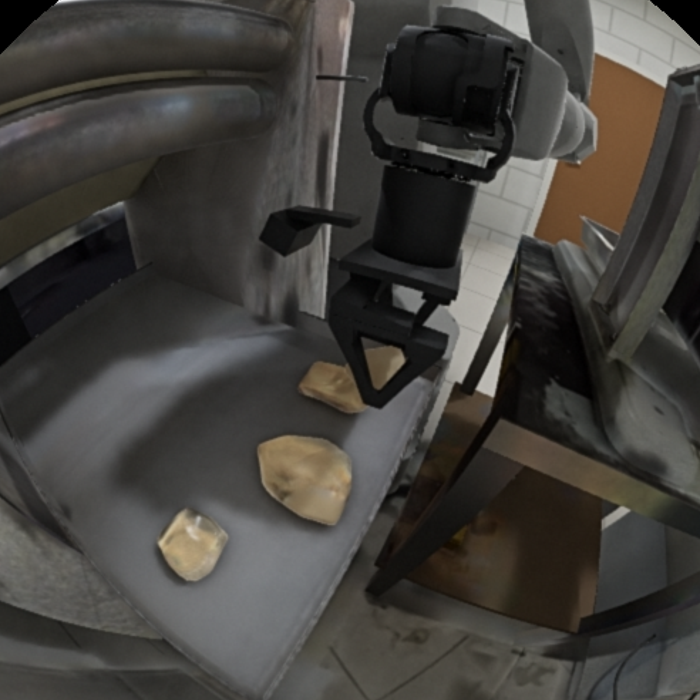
Looking at point (x=454, y=433) and point (x=170, y=317), what sits nearer the lens is point (x=170, y=317).
Looking at point (x=226, y=491) and point (x=584, y=608), what sits nearer the lens is point (x=226, y=491).
Looking at point (x=263, y=391) and point (x=83, y=171), what sits nearer the lens is point (x=83, y=171).
Seen from the camera, point (x=39, y=423) lies at a depth of 243 mm.
